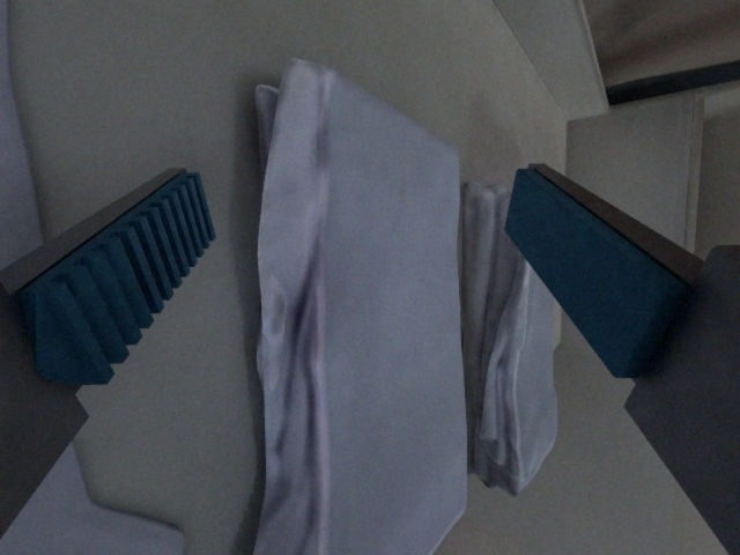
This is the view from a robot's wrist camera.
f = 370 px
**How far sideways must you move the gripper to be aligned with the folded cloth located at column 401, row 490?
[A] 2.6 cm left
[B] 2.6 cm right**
B

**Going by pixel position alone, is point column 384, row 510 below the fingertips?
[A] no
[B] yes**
B

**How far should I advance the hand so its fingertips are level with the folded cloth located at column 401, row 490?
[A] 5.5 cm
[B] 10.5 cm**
A

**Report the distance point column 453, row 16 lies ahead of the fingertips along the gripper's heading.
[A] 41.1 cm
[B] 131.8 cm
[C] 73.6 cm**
A

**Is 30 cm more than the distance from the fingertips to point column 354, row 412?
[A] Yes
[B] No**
A

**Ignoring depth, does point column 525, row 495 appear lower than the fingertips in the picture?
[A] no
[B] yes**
B

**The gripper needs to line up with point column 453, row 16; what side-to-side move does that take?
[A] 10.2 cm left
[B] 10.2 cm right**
B

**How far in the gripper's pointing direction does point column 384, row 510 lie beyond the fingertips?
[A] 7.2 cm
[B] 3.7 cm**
B

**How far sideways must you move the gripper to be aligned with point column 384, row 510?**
1.3 cm right

